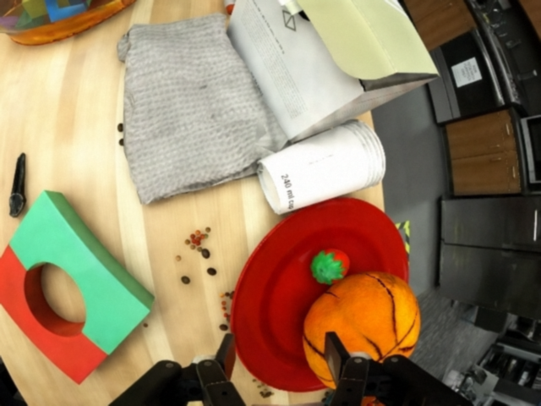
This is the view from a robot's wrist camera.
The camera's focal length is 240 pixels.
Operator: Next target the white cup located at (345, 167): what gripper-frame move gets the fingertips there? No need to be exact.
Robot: 2 inches right, 5 inches up and 2 inches forward to reach the white cup located at (345, 167).
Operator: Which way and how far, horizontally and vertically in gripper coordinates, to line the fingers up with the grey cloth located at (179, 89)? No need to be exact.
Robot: The in-plane displacement from the gripper axis to the grey cloth located at (179, 89) amounts to 4 inches left and 8 inches up.
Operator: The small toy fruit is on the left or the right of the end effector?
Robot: For the small toy fruit, it's right.
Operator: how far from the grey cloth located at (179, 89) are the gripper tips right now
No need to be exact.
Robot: 9 inches from the fingertips.
